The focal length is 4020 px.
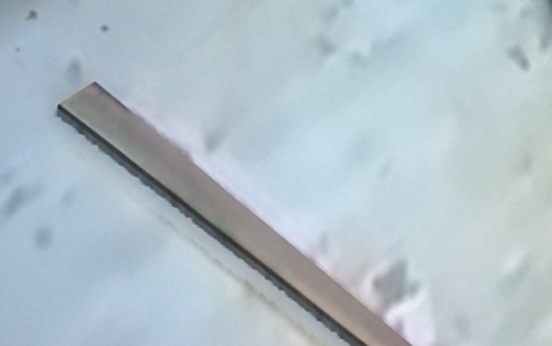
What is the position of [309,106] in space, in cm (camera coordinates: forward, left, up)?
(116.0, -1.0, 1.9)

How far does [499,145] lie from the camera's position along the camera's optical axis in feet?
3.832

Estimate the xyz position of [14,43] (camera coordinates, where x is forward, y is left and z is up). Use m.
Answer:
(1.147, 0.074, 0.037)

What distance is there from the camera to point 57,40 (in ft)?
3.776

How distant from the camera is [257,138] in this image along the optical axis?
115.1 cm

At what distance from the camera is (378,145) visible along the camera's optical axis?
115.9 cm

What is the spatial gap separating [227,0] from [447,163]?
0.079 m

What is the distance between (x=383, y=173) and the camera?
1.155m

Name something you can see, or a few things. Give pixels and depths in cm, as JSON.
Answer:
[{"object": "thin wooden stick", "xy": [334, 302], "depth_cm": 112.8}]

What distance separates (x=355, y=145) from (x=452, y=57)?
4.4cm

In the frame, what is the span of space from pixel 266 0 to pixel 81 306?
0.117 metres

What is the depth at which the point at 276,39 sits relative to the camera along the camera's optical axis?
1.167 metres

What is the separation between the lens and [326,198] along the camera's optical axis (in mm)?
1147

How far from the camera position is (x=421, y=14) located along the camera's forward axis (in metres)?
1.182

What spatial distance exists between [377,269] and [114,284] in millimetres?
76
